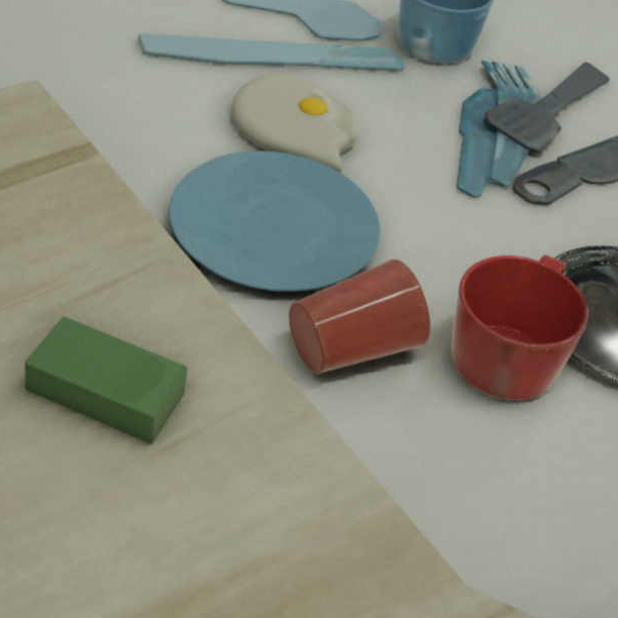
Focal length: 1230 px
Give me the width of the red cup at pixel (327, 325), please. Use cm. Just the number.
3.6

Which one is more in the foreground, the blue plate at pixel (303, 223) or the gray spatula?
blue plate

Camera-wise, the light blue utensil at pixel (314, 16) or the red cup at pixel (327, 325), which is closer?
red cup

Please estimate the real-world length of the red cup at pixel (327, 325), taking its longest visible dimension. Use cm. Just the number.
6.2

Range to the gray knife at pixel (604, 161) (cm)? Just the number.
69.4

